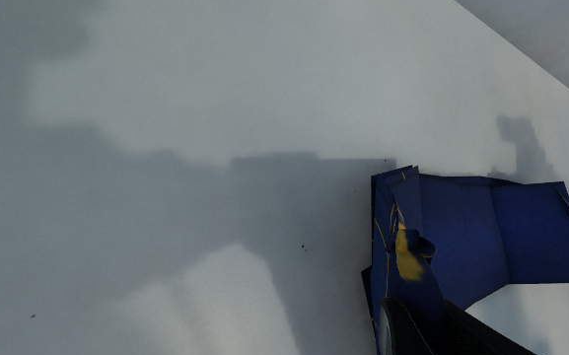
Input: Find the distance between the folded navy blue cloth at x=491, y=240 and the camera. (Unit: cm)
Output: 32.9 cm
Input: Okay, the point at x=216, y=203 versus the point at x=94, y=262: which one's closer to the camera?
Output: the point at x=94, y=262
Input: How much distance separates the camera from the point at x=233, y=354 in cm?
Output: 16.6 cm
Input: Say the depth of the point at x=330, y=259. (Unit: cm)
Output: 21.3 cm
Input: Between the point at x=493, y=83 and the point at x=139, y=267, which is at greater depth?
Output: the point at x=493, y=83
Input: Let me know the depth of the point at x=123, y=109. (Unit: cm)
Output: 15.5 cm
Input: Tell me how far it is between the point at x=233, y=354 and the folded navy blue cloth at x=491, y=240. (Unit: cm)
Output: 31.9 cm
